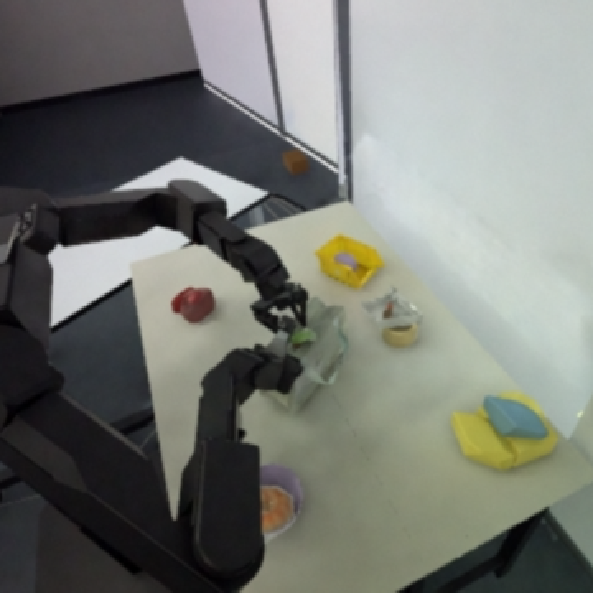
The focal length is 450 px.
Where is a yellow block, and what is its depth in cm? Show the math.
Location: (488, 445)
Endpoints: (472, 459), (490, 423)
Span in the image = √((490 - 472)² + (459 - 423)²) = 40 px
True span ≈ 8.2 cm
Distance from the camera = focal length × true span / span in the image = 450 × 8.2 / 40 = 92.2 cm
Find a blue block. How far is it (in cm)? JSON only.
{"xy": [501, 409], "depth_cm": 87.6}
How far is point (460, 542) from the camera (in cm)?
82.1
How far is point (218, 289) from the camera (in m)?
1.37
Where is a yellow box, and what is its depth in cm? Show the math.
Location: (338, 244)
Endpoints: (329, 276), (365, 245)
Span in the image = √((365 - 329)² + (276 - 245)²) = 48 px
True span ≈ 14.5 cm
Distance from the camera = focal length × true span / span in the image = 450 × 14.5 / 48 = 135.9 cm
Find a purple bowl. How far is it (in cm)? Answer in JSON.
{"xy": [277, 475], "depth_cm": 90.0}
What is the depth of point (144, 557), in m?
0.52
